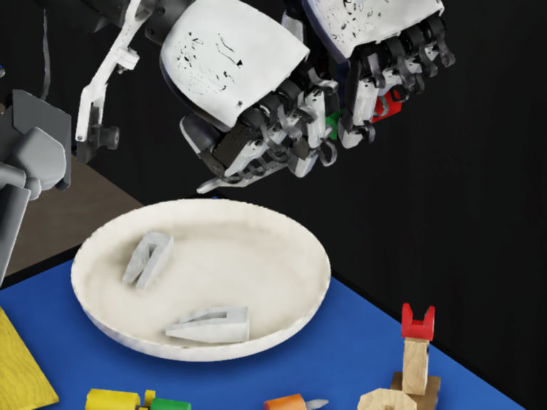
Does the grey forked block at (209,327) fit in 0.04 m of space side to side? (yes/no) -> yes
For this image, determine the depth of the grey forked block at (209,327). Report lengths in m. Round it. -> It's roughly 1.6 m from the lens.
